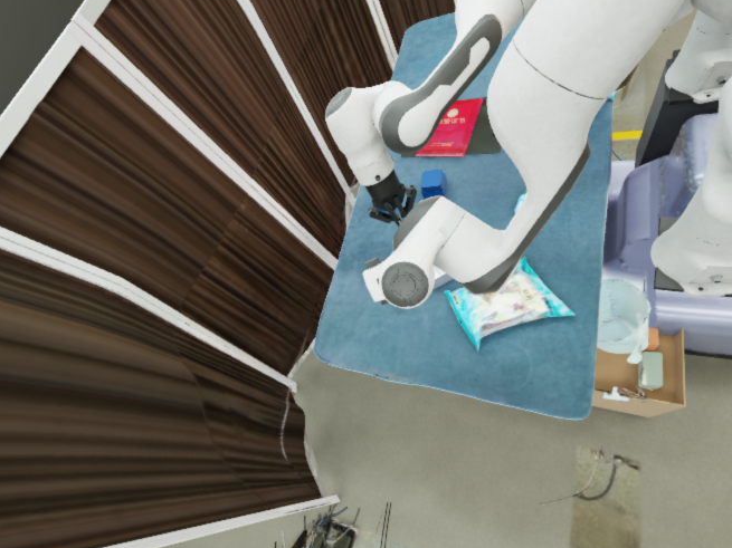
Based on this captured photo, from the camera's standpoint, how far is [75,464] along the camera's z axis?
0.70m

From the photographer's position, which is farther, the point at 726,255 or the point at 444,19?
the point at 444,19

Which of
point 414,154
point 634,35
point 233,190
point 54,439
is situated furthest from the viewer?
point 414,154

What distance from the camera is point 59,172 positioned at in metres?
0.75

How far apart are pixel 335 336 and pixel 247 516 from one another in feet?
2.02

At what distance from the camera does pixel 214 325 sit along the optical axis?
3.999ft

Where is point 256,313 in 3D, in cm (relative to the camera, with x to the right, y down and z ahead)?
(-42.4, 15.4, 136.6)

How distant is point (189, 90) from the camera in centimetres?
96.3

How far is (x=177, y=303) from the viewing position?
106.2 cm

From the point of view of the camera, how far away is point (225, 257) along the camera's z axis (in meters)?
1.15

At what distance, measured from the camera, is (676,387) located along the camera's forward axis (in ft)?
3.32

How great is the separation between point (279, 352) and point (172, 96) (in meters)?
1.06

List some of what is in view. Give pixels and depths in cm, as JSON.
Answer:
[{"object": "pale green box", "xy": [648, 375], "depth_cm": 101.3}]

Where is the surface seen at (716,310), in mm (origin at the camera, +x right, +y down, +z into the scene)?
(943, 102, 982)

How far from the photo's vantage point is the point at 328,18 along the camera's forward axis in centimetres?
134.6

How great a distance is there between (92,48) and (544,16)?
87.7 cm

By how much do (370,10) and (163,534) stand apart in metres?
1.84

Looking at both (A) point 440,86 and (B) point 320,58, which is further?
(B) point 320,58
